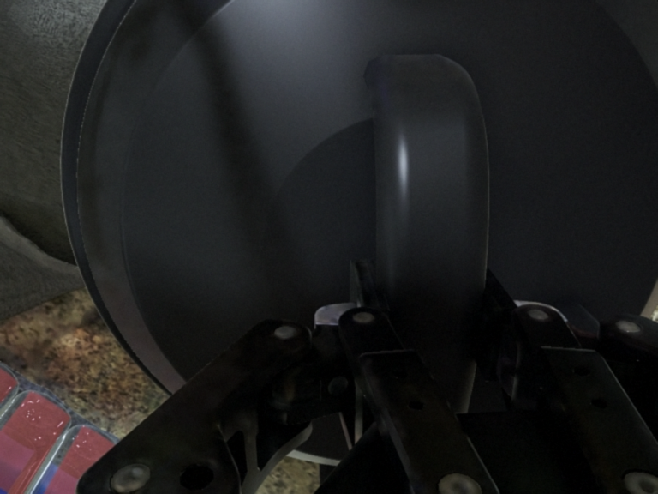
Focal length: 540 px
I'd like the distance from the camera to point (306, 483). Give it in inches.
23.8 inches
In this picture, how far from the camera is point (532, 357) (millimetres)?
108 millimetres
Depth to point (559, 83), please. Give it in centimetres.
17.5 centimetres
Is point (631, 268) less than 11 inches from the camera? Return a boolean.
True
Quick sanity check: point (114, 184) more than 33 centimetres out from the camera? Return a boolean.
False
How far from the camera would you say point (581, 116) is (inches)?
7.0 inches
